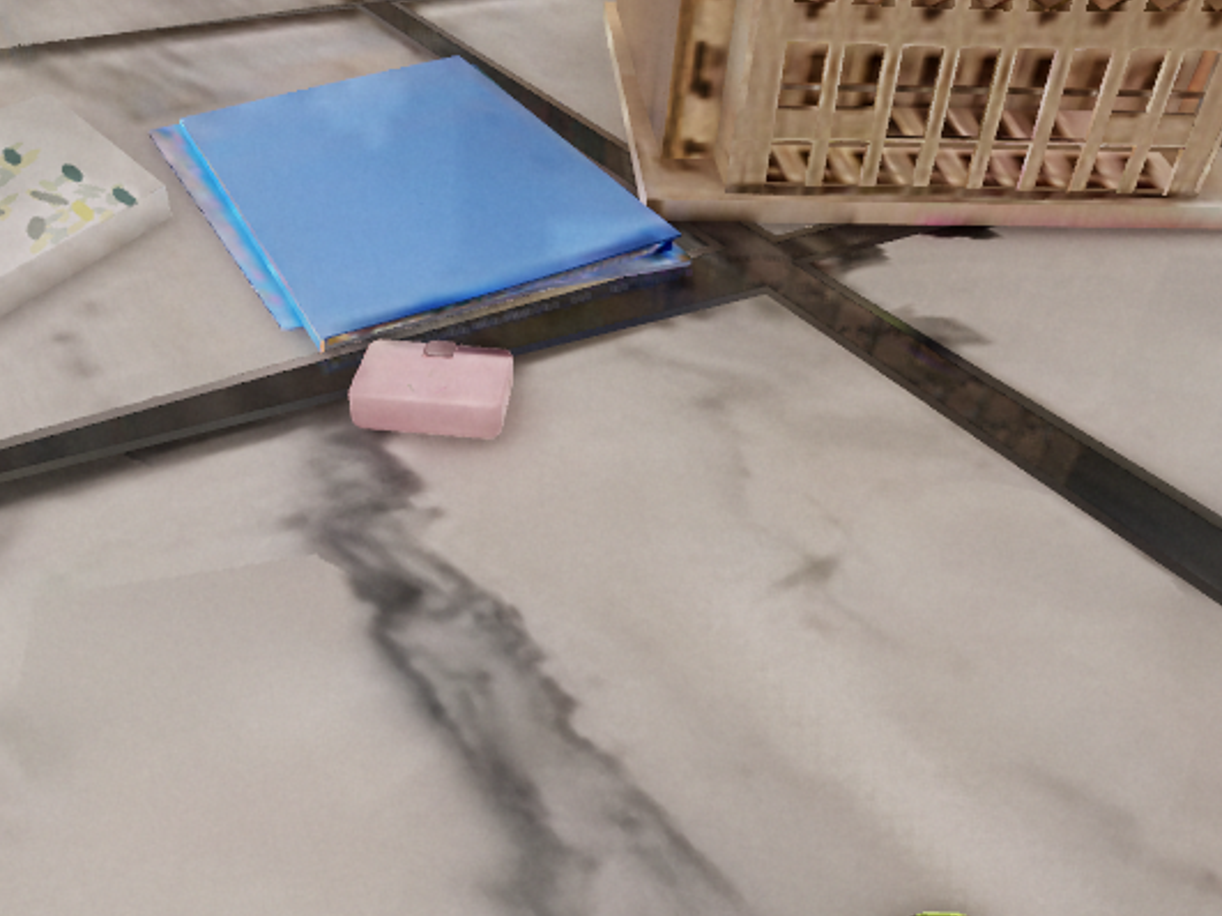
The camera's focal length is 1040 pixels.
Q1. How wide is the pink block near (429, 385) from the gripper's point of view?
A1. Something like 2.7 inches.

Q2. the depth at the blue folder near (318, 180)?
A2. Roughly 25.1 inches.

